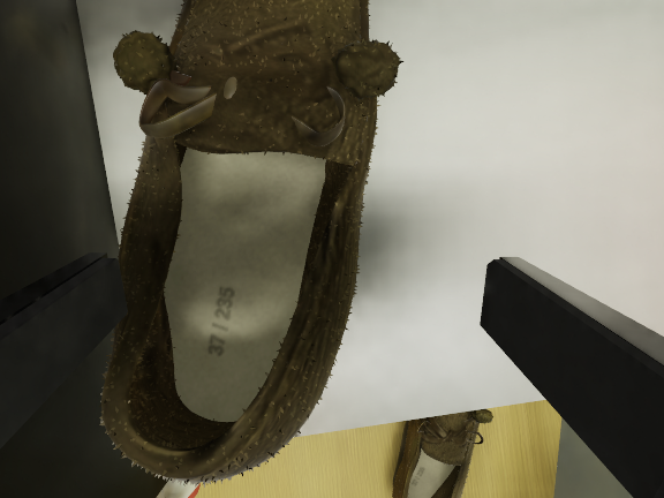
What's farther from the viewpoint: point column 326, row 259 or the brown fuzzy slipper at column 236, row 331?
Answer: The brown fuzzy slipper at column 236, row 331.
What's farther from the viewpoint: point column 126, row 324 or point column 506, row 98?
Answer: Point column 506, row 98.
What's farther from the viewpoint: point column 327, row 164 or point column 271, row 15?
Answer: Point column 327, row 164.
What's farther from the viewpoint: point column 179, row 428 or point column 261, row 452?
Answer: Point column 179, row 428.
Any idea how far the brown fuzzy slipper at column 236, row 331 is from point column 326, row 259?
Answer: 6.9 centimeters.
